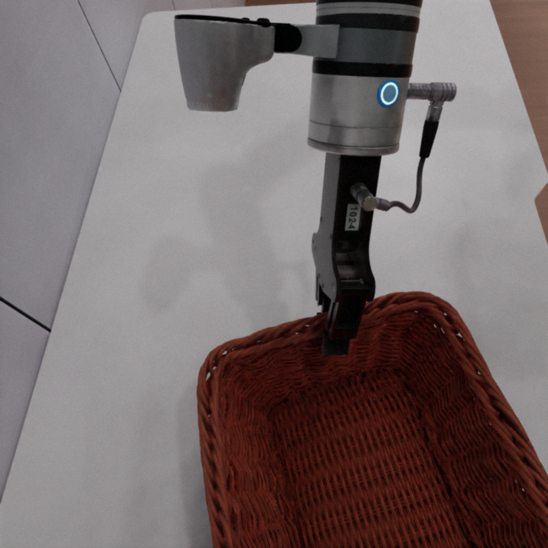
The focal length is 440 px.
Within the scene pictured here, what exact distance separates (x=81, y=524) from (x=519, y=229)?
0.559m

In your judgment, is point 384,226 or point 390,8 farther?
point 384,226

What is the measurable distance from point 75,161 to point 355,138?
0.444 m

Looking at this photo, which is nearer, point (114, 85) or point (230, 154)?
point (230, 154)

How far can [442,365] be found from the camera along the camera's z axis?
34.3 centimetres

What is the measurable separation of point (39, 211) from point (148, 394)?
0.784 ft

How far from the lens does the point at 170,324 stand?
500 mm

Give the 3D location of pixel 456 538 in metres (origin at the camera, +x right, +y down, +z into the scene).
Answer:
(0.135, 0.194, 0.327)

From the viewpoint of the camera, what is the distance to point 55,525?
411 millimetres

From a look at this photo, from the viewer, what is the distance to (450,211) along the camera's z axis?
1.784 feet

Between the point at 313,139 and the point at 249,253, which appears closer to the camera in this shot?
the point at 313,139

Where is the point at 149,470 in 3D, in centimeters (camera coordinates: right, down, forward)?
(-12.0, 19.0, 42.8)

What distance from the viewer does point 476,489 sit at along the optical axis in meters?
0.319

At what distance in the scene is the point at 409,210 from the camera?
271 mm

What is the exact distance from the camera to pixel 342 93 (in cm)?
24.5

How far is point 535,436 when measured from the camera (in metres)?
0.416

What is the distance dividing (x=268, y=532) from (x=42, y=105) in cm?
49.5

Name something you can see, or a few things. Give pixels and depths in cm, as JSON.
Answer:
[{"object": "orange basket", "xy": [252, 511], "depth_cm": 31.4}]
